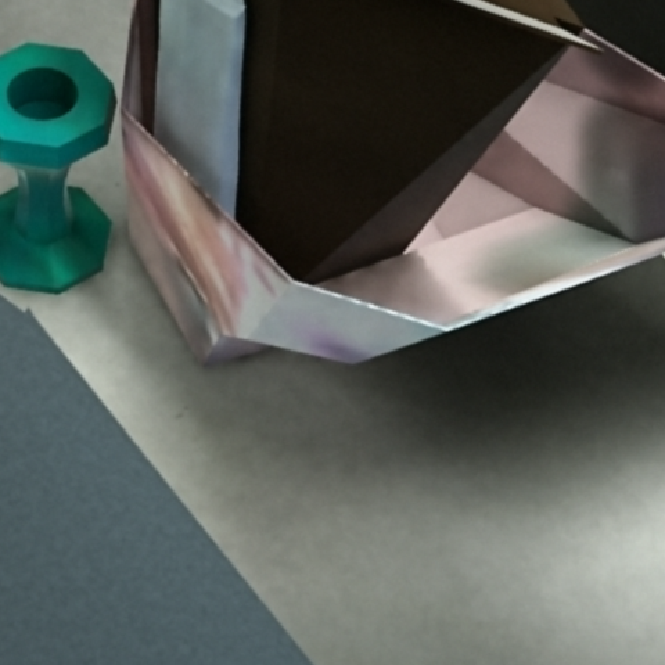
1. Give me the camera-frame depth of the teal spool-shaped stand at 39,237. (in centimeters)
around 196cm
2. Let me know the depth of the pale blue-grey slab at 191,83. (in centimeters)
around 174cm
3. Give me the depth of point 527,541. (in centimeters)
around 186cm
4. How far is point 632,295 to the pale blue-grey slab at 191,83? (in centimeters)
around 54cm
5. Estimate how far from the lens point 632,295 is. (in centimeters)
around 204cm
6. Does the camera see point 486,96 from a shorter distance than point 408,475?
yes
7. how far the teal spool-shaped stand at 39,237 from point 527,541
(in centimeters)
around 54cm
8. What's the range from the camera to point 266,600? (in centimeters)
around 180cm
